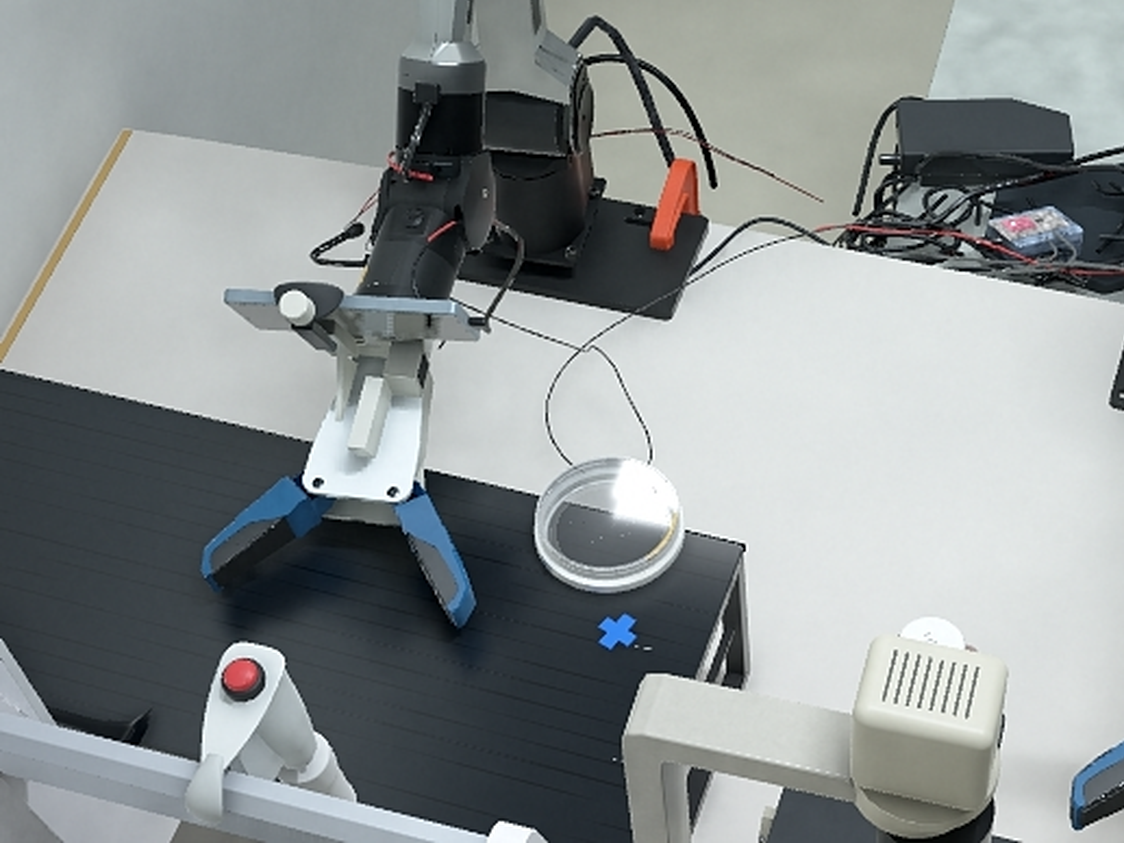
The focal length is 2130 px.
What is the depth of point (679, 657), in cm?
127.3
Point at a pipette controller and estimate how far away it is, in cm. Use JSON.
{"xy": [270, 718], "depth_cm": 96.3}
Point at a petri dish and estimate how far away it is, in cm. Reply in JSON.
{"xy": [651, 572], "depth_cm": 130.4}
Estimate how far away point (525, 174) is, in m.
1.59
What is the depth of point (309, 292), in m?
1.24
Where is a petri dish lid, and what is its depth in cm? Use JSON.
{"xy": [575, 531], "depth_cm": 131.0}
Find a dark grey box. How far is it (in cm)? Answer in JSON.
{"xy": [998, 135], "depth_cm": 179.7}
